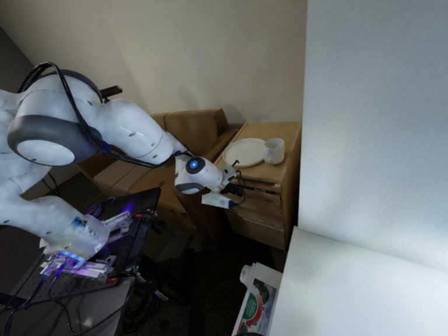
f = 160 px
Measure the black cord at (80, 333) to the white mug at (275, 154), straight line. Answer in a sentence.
The actual distance between the black cord at (80, 333) and the white mug at (275, 154) is close to 33.7 inches.
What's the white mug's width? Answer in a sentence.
The physical width of the white mug comes out to 3.4 inches.
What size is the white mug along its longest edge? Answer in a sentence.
End to end, the white mug spans about 4.9 inches.
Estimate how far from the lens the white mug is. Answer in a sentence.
The range from the camera to the white mug is 29.3 inches.
